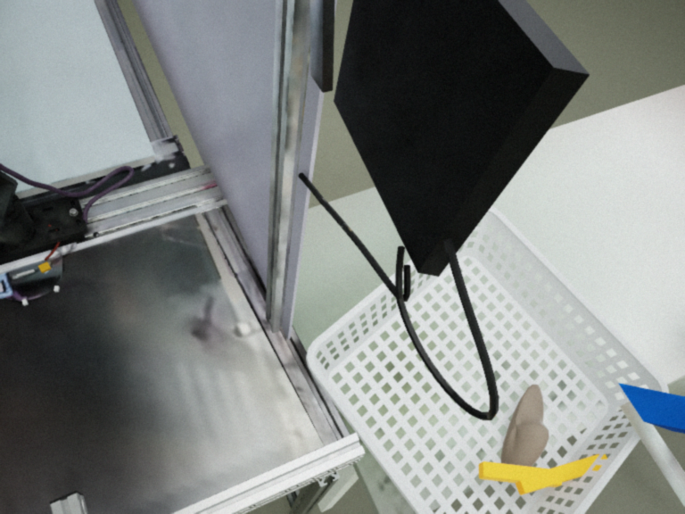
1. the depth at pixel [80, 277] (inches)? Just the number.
34.5
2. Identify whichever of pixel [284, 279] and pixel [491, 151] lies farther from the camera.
pixel [284, 279]
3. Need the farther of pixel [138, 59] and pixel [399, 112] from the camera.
pixel [138, 59]
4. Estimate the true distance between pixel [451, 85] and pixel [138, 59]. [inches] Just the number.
38.5
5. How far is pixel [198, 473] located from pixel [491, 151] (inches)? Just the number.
25.4
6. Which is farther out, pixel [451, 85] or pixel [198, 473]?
pixel [198, 473]
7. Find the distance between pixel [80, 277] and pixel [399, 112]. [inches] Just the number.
26.9
